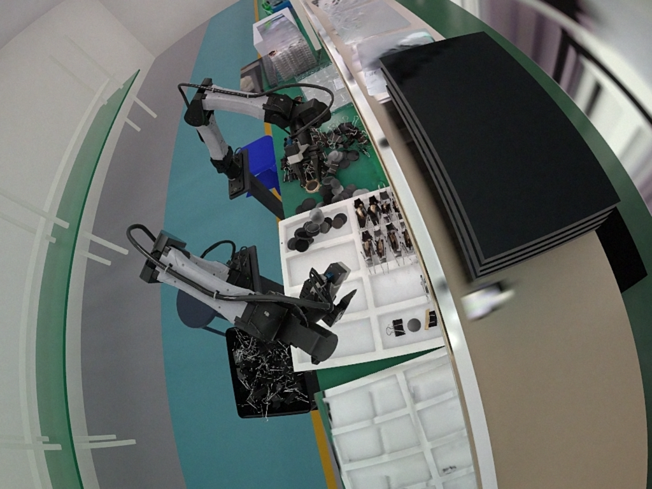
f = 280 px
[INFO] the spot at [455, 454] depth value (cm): 50.3
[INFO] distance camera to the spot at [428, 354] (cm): 60.7
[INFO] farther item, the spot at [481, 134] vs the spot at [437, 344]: spot at [437, 344]
